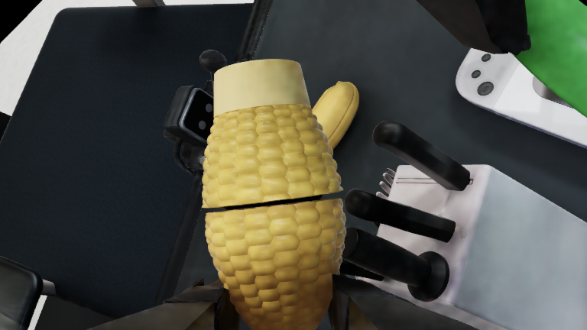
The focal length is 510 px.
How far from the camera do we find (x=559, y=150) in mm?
357

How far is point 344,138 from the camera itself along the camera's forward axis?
0.430 meters

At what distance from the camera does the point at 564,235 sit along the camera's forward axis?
26.7cm

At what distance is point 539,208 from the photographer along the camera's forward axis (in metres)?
0.257

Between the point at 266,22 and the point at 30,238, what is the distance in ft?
2.034

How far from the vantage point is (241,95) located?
133 millimetres

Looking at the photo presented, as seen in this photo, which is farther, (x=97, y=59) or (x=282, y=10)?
(x=97, y=59)

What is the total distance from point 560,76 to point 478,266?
165 mm

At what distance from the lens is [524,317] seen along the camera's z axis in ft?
0.818

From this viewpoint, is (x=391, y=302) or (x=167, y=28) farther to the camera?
(x=167, y=28)

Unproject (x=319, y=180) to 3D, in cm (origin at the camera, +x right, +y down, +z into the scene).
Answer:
(0.7, 0.4, 13.0)

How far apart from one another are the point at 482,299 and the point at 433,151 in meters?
0.072

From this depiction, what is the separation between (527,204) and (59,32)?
103.1 centimetres

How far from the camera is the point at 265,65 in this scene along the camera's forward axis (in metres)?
0.134

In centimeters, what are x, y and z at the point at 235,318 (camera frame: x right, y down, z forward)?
(-1.7, 4.4, 14.4)

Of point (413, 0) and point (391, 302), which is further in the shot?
point (413, 0)

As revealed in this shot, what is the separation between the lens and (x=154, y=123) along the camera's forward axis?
33.27 inches
